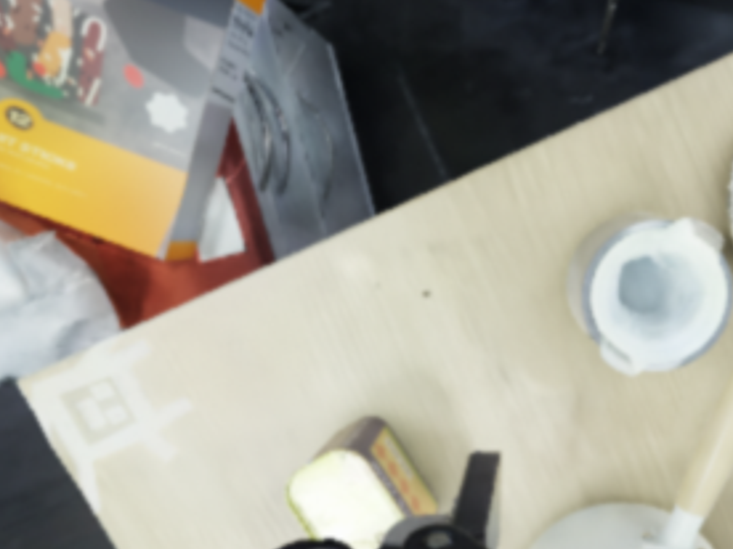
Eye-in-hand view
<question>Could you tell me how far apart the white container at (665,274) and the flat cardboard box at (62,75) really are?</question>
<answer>535 mm</answer>
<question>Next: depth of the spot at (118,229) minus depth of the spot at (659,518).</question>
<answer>260 mm</answer>
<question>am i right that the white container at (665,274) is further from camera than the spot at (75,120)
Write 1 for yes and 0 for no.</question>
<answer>0</answer>
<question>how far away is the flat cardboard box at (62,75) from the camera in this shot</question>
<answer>667 mm</answer>
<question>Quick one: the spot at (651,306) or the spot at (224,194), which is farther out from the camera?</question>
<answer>The spot at (224,194)</answer>
